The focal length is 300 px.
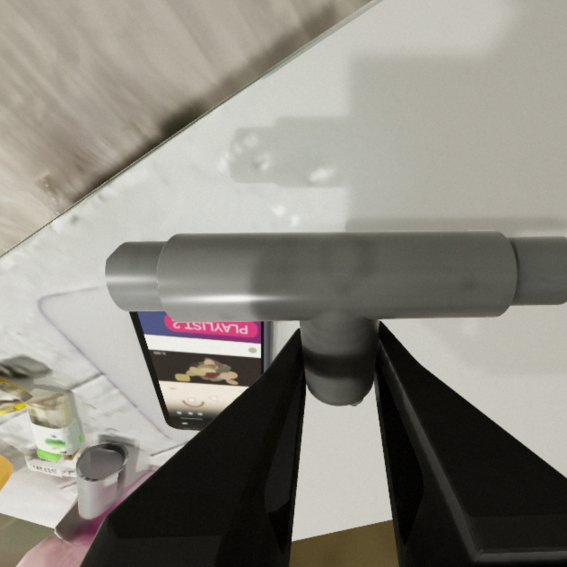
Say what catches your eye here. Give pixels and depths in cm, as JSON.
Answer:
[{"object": "small grey tee", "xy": [370, 265], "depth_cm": 7.3}]

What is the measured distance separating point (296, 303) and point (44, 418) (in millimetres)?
254

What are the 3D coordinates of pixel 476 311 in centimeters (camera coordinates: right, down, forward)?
(5.3, 0.8, 7.2)

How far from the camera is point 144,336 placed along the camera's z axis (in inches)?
7.41

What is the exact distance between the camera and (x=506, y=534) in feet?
0.110

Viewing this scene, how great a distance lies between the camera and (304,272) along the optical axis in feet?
0.248

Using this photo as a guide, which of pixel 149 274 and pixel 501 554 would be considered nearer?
pixel 501 554

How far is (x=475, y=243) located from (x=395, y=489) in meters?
0.072

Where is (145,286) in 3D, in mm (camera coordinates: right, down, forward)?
(-34, 0, 88)

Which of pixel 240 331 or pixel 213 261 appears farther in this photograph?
pixel 240 331

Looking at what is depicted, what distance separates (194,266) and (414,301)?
0.057 m

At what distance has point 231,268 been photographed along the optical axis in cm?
7.9

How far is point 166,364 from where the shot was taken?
0.201 metres

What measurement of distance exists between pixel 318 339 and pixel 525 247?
63mm

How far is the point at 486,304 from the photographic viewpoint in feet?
0.228

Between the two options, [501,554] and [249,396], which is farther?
[249,396]

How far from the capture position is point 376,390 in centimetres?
10.2

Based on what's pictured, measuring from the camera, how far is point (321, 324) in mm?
83
